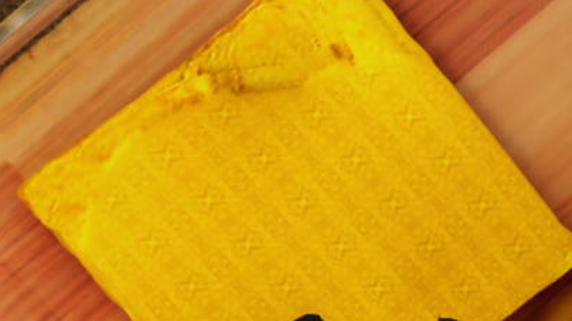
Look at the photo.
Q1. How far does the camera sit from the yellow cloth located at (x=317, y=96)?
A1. 8.1 inches

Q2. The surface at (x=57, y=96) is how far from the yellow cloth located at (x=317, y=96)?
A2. 2.6 inches

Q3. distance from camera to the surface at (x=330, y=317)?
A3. 8.3 inches

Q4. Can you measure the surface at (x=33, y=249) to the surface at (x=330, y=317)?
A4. 3.1 inches

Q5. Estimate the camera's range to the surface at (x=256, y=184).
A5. 8.1 inches

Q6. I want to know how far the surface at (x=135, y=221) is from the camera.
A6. 8.1 inches

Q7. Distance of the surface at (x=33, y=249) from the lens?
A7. 8.3 inches

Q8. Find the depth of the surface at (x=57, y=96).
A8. 8.2 inches

